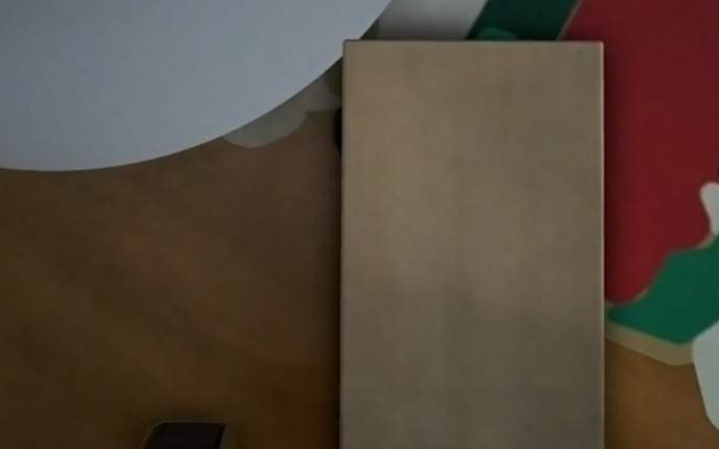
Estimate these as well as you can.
Q: How much is the distance from the spot at pixel (355, 186) to the wooden block @ (446, 269)? Give it in cm.
A: 1 centimetre
Q: how far away is the wooden block @ (446, 269) from the camera in this shot
A. 10 centimetres B. 5 centimetres C. 3 centimetres
A: A
Q: Could you estimate how far the spot at pixel (544, 327) is from the camera?
A. 5 centimetres B. 10 centimetres C. 1 centimetre D. 2 centimetres
A: B
